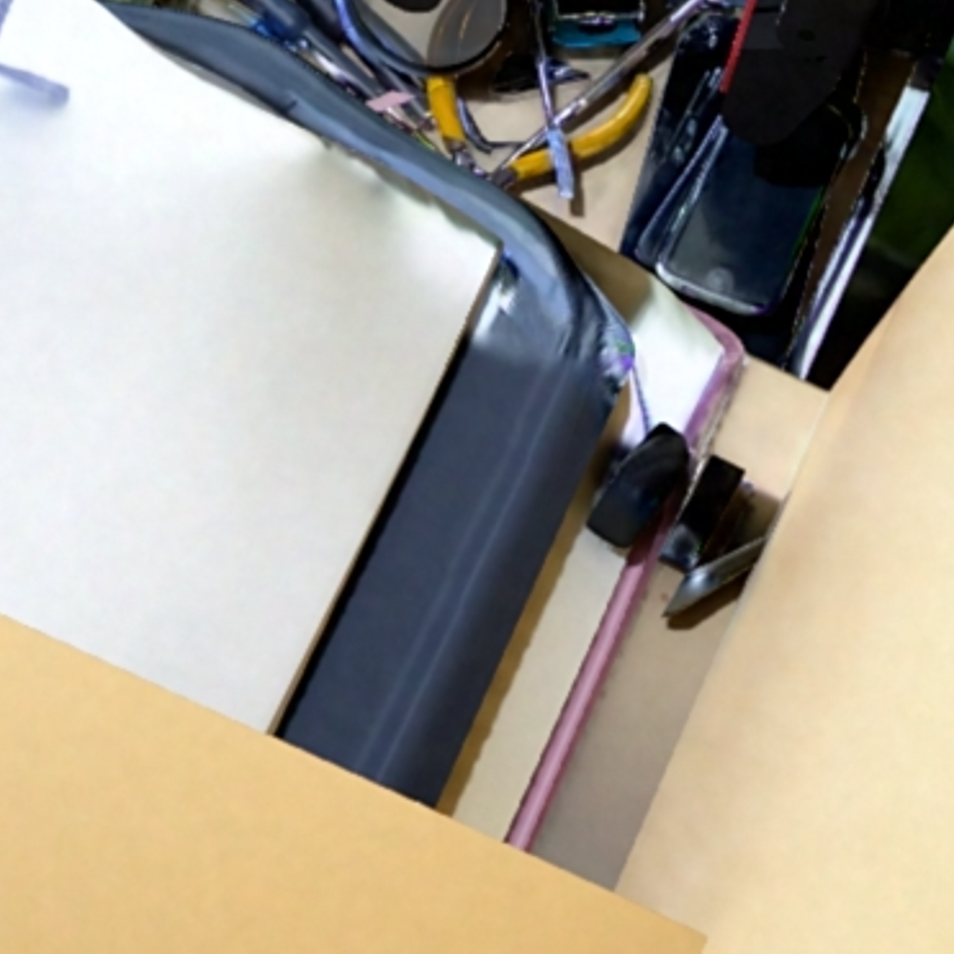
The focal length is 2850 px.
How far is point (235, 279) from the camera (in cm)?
81.3
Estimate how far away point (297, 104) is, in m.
0.862
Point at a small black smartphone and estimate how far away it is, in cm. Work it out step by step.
Position in the image: (744, 227)
Edge pixels: (700, 174), (814, 223)
Size in the image = sqrt((814 - 700)^2 + (223 - 174)^2) = 124 px
True size: about 4.5 cm
Depth = focal length * true size / size in the image = 2850 * 4.5 / 124 = 103.4 cm
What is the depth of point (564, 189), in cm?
103.8
